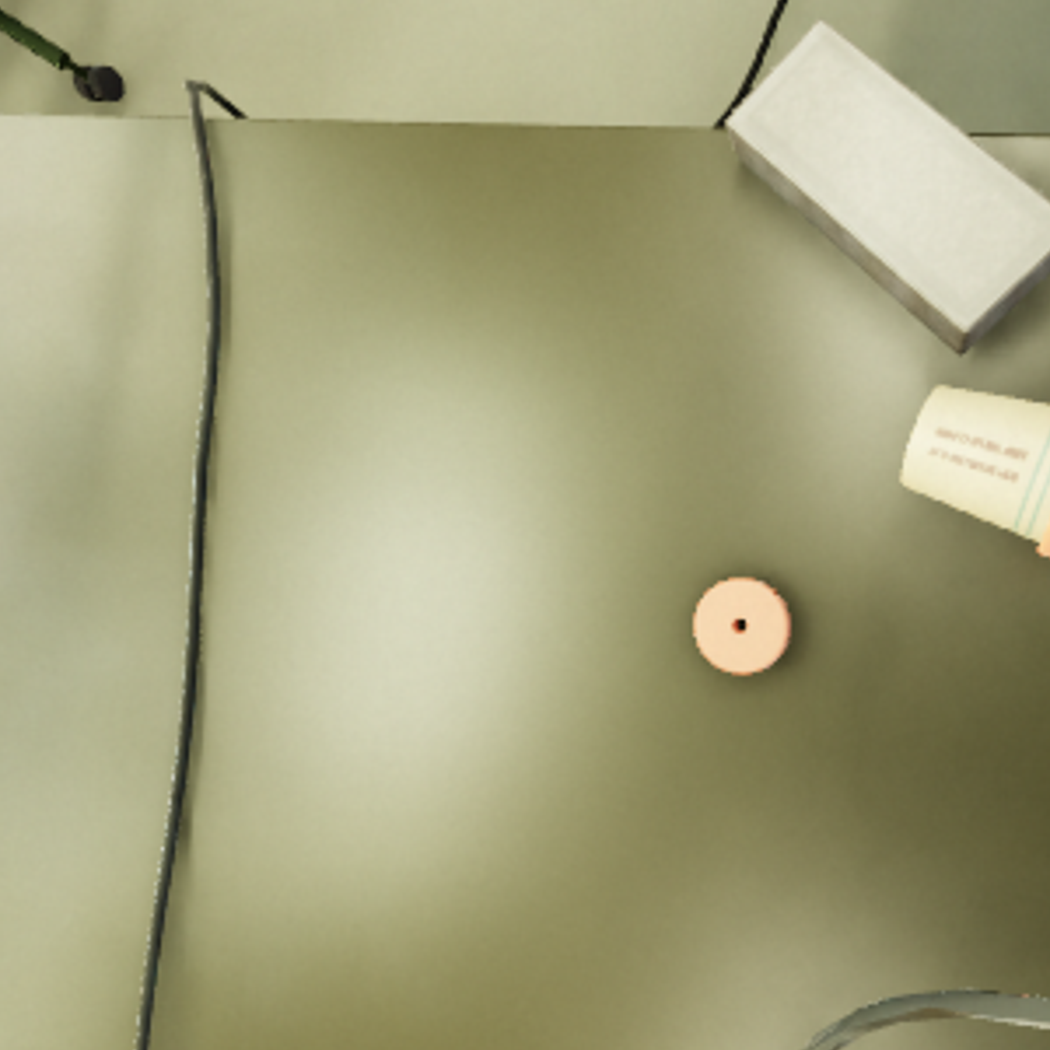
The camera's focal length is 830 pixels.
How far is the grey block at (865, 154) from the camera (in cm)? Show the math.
Physical size ~ 12.7 cm
Edge pixels: (771, 70), (1024, 295)
Apparent size = sqrt((1024 - 771)**2 + (295 - 70)**2) = 339 px
Depth = focal length * physical size / apparent size = 830 * 12.7 / 339 = 31.1 cm
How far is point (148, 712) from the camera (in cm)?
42.9
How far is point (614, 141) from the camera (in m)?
0.36
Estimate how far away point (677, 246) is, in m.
0.35
